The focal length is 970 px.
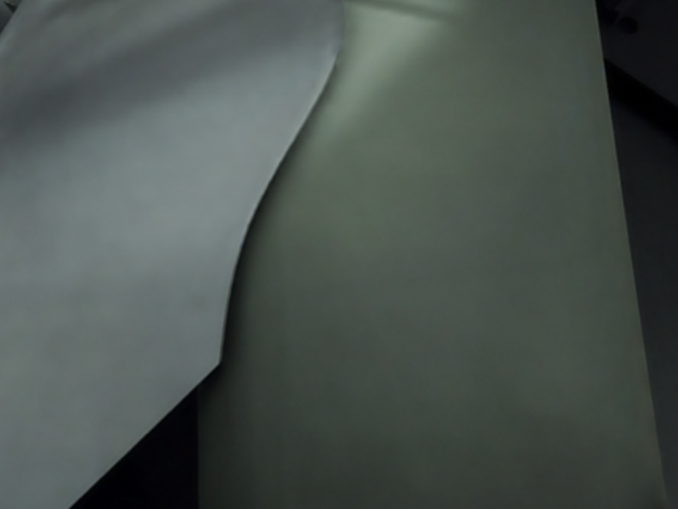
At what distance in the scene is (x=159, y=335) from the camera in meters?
0.16

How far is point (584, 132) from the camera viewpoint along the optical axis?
189mm

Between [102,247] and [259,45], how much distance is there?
0.151 ft

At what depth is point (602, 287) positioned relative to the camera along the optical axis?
0.588 feet

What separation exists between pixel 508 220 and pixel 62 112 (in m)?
0.08

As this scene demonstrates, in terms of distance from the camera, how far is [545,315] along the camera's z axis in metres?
0.17

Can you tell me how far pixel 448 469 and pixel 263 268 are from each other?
0.05 meters

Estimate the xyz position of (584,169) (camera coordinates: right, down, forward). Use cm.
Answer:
(4.6, -1.6, 18.6)

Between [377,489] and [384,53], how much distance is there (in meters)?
0.08

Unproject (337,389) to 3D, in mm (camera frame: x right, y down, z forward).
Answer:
(0, 23, 167)

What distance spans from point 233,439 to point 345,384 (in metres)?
0.02

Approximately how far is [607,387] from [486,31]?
0.07 metres

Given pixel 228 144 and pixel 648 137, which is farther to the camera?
pixel 648 137

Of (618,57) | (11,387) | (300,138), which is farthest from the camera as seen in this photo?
(618,57)

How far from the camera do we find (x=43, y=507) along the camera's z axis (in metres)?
0.16

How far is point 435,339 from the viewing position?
0.17 m

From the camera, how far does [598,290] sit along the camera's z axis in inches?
7.03

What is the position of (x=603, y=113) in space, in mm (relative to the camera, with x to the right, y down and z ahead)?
(52, -28, 196)

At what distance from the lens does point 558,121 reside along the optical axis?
7.39 inches

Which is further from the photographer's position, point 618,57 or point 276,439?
point 618,57

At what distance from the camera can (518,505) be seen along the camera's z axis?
0.17 metres

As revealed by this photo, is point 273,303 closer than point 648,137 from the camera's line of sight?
Yes

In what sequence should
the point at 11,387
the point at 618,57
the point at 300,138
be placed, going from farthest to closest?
the point at 618,57 > the point at 300,138 > the point at 11,387
